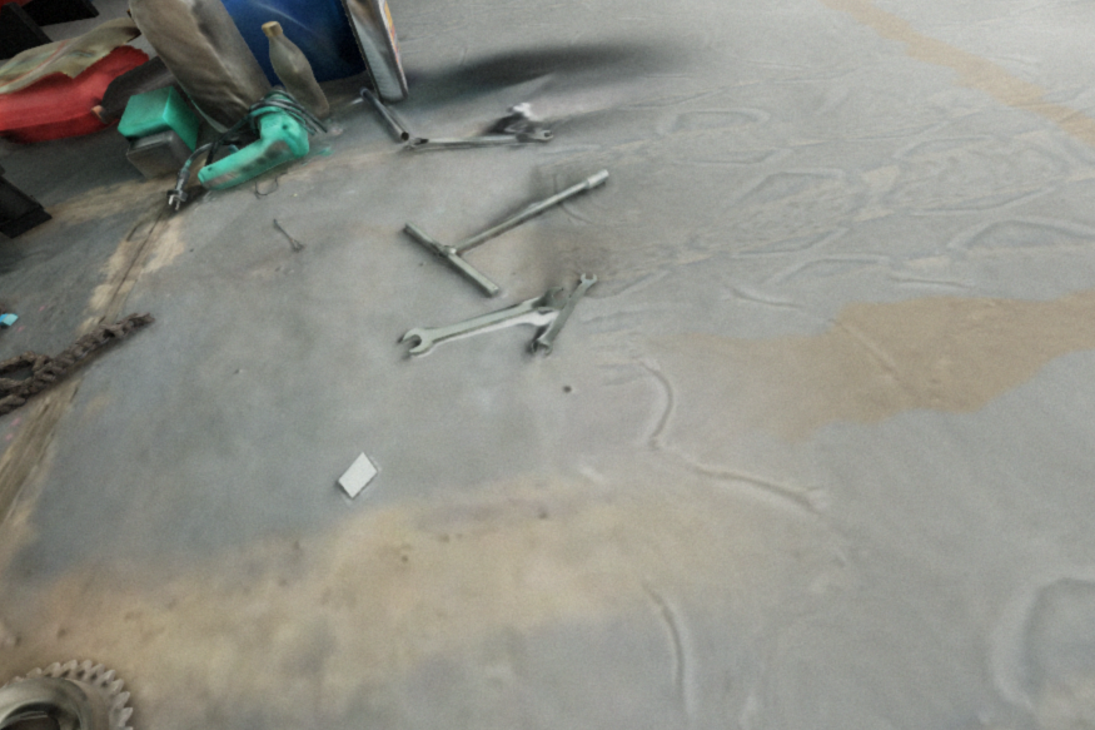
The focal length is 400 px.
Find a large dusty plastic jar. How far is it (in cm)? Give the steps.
Pixel: (178, 33)
Edge pixels: (170, 70), (233, 23)
Apparent size = sqrt((233 - 170)^2 + (70 - 23)^2) = 79 px
Real size ≈ 13.6 cm
Distance from the camera = focal length * real size / apparent size = 400 * 13.6 / 79 = 68.9 cm
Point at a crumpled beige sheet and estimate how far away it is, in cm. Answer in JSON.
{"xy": [39, 68], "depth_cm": 84.2}
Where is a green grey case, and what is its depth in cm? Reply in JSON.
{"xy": [162, 144], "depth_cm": 68.0}
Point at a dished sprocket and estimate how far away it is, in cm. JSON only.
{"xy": [84, 700], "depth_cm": 27.8}
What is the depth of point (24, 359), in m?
0.480
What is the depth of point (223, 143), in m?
0.683
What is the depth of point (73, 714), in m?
0.279
